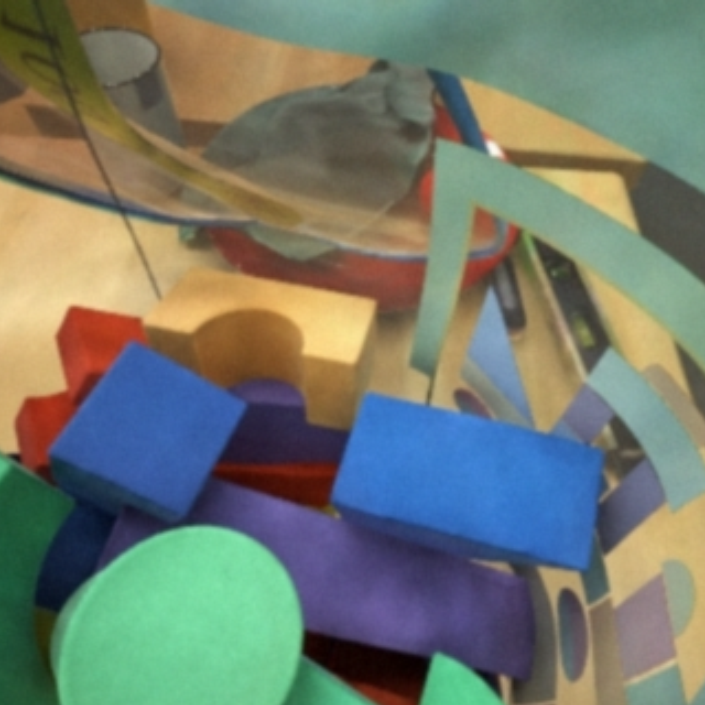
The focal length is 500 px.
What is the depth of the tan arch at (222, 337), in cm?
17.3
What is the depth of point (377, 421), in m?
0.15
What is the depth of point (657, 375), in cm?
11.9
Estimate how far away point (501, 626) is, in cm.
19.5
